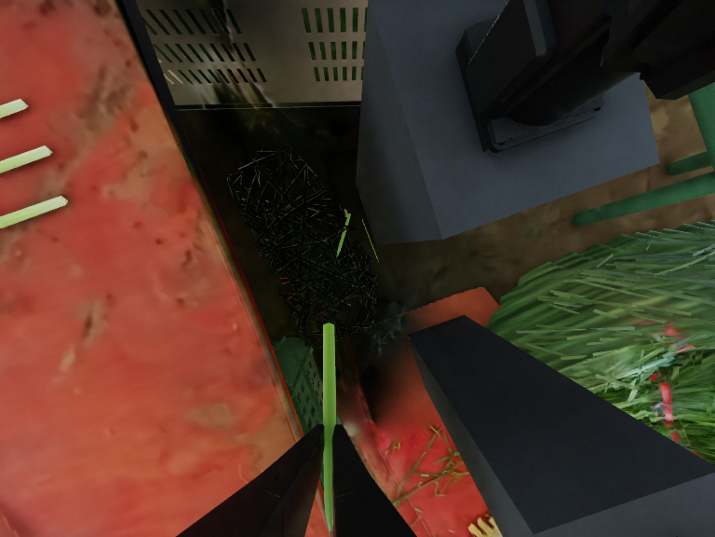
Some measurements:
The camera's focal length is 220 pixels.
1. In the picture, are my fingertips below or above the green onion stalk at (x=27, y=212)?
below
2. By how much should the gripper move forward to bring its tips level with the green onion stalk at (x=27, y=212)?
1.6 centimeters
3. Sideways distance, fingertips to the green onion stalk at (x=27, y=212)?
16.8 centimeters left
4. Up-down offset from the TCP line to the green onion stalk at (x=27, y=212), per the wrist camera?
11.3 centimeters up
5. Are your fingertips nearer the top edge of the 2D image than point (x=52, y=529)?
yes
